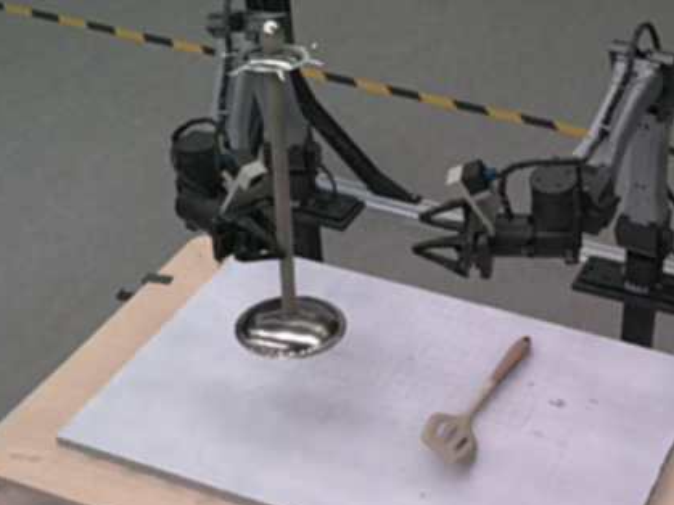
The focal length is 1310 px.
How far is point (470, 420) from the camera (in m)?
1.843
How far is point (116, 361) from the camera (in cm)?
196.5
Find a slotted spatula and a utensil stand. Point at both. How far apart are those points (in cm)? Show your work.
Slotted spatula: pixel (446, 452), depth ≈ 174.9 cm
Utensil stand: pixel (287, 336), depth ≈ 174.4 cm
Gap across the image ≈ 26.3 cm
Depth gap = 174.9 - 174.4 = 0.5 cm
Distance = sqrt(gap across the image^2 + depth gap^2) = sqrt(26.3^2 + 0.5^2) = 26.3 cm
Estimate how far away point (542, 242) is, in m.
1.627
